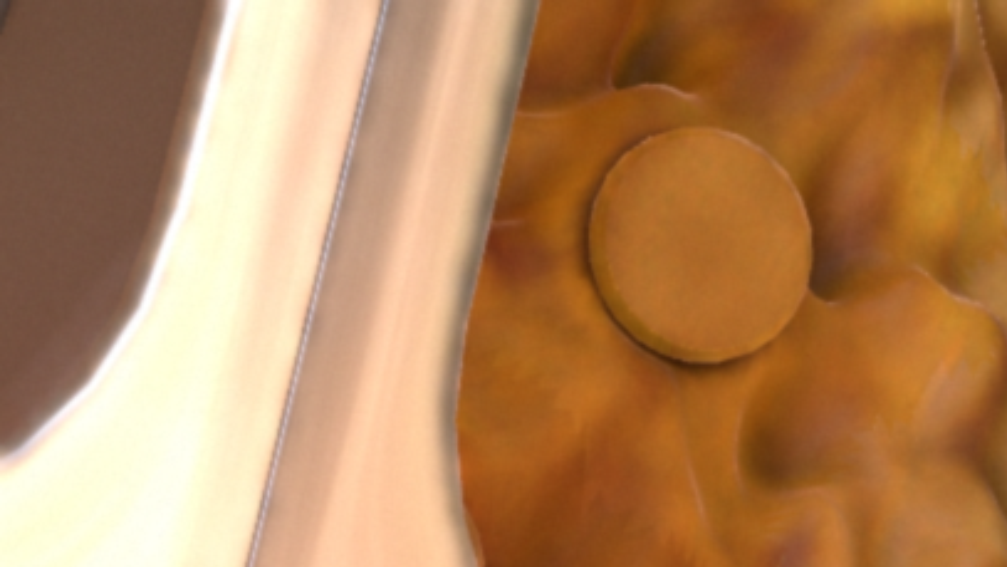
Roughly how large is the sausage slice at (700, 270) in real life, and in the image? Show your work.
Actual size ≈ 2.8 cm
Edge pixels: (700, 128), (700, 360)
Size in pixels = 360 - 128 = 232 px
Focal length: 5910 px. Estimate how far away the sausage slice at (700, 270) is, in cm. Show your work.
Depth = focal length * actual size / size in pixels = 5910 * 2.8 / 232 = 71.3 cm
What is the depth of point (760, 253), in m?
0.701
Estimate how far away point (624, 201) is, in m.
0.695
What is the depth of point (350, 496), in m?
0.540
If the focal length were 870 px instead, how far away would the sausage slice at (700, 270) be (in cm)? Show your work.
Depth = focal length * actual size / size in pixels = 870 * 2.8 / 232 = 10.5 cm
